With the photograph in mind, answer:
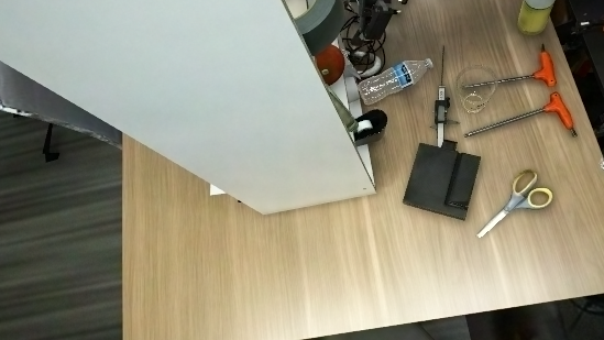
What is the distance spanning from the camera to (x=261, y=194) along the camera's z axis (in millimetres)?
1027

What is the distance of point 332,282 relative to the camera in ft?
3.612

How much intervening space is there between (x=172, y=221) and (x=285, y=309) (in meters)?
0.389

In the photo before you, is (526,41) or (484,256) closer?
(484,256)

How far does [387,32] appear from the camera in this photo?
1.257m

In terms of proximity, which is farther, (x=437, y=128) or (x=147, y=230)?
(x=147, y=230)

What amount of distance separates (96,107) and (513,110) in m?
0.923

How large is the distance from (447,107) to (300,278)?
553 mm

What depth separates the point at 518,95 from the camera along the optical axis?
1108mm

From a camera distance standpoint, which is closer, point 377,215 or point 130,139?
point 377,215

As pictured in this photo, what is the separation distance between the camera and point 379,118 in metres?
1.111

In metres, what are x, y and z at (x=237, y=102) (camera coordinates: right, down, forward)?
(-0.086, -0.090, 0.627)

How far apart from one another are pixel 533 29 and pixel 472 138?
31.7cm

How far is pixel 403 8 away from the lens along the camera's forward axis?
126.7 cm

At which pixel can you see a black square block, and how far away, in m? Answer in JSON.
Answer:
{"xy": [445, 194], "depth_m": 1.065}

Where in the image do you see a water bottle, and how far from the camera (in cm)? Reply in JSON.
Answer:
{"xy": [414, 68], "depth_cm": 113.9}

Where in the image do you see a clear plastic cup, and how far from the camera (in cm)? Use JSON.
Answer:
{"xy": [480, 86], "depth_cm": 110.4}

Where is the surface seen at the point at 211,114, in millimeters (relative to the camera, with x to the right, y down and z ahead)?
(-124, -76, 652)

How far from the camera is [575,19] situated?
3.598 feet

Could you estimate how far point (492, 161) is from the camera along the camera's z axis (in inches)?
42.51
